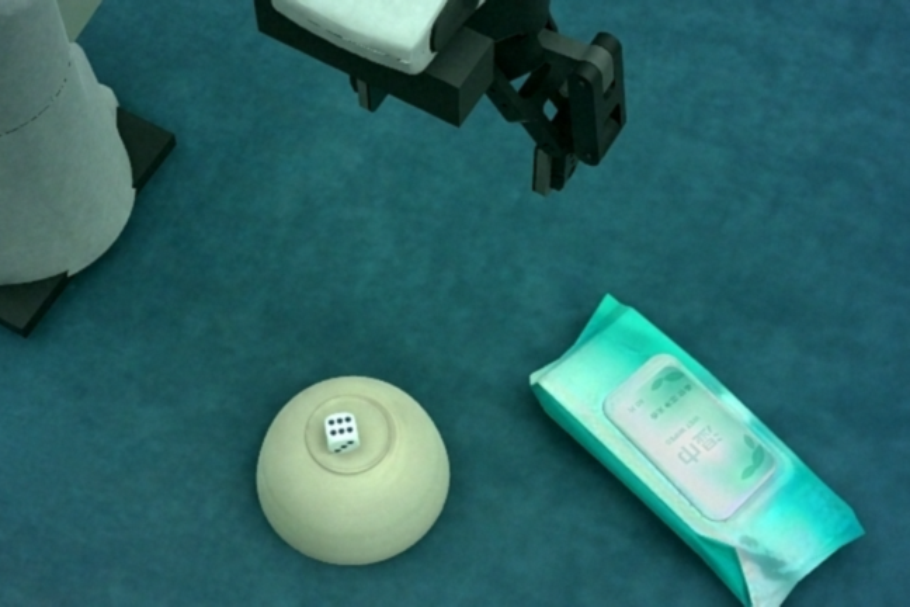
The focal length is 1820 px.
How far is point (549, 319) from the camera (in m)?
1.137
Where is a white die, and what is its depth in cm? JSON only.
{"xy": [339, 436], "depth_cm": 102.2}
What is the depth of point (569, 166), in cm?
79.9
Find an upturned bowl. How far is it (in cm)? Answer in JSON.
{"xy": [295, 481], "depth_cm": 103.9}
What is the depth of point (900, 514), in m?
1.063
